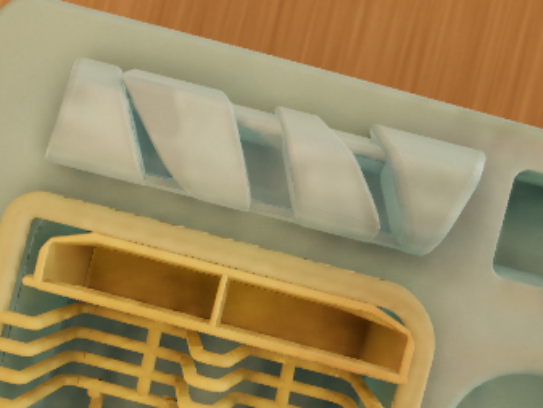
(1) camera to the spot at (x=186, y=226) longer than camera to the yellow dish rack at (x=192, y=291)?
Solution: No
(2) Depth of the spot at (x=327, y=329) from the viewer? Answer in centimeters. Round it.
Solution: 25 centimeters
(3) what is the distance from camera to the spot at (x=100, y=345) minus the distance to the spot at (x=179, y=165)
Answer in centimeters. Round it.
Solution: 7 centimeters
